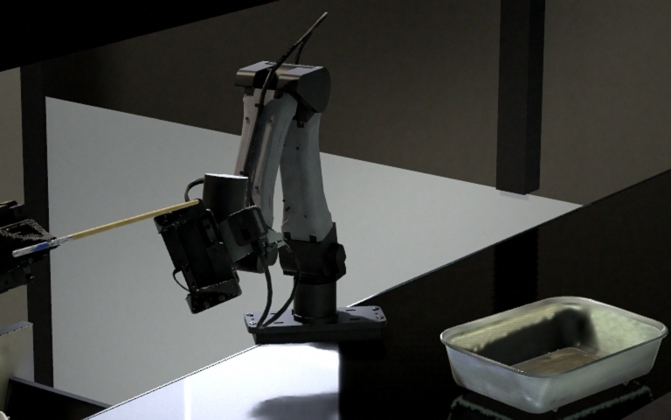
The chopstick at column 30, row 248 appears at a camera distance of 2.87 m.
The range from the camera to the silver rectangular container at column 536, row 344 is 3.44 m.
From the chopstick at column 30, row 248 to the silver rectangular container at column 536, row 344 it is 0.87 m.
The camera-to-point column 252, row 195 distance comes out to 3.24 m.
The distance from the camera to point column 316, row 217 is 3.43 m.
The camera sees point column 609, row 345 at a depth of 3.44 m.
